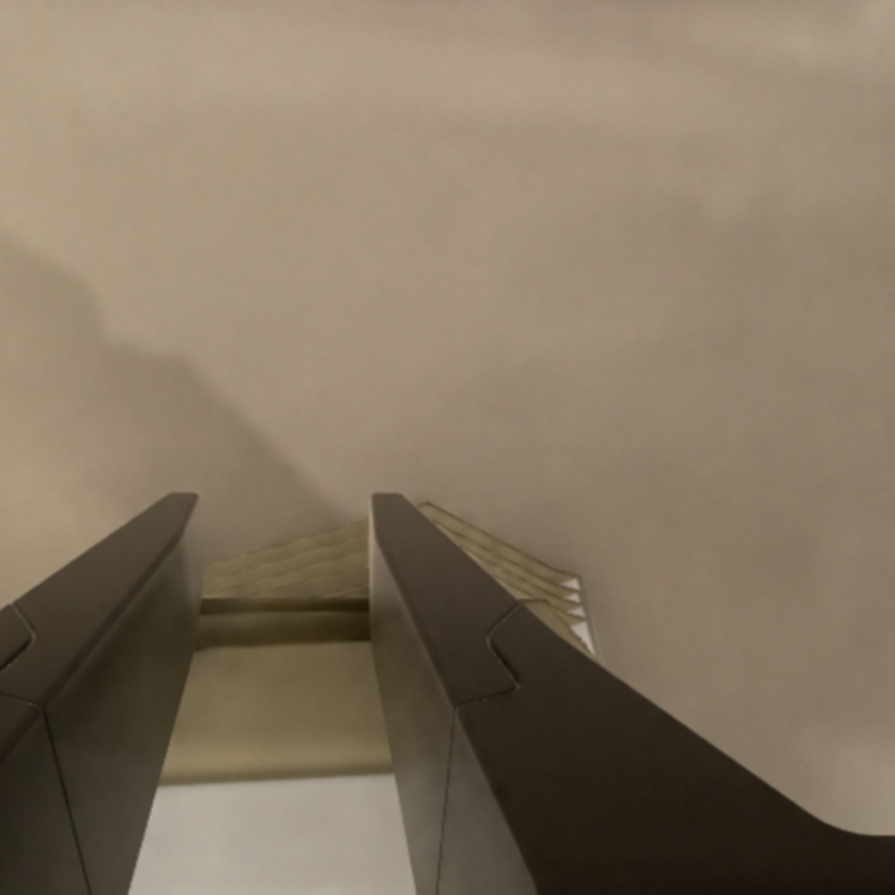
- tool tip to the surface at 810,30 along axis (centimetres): 3.6
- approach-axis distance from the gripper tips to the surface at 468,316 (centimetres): 3.4
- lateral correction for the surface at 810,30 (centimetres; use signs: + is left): -6.7
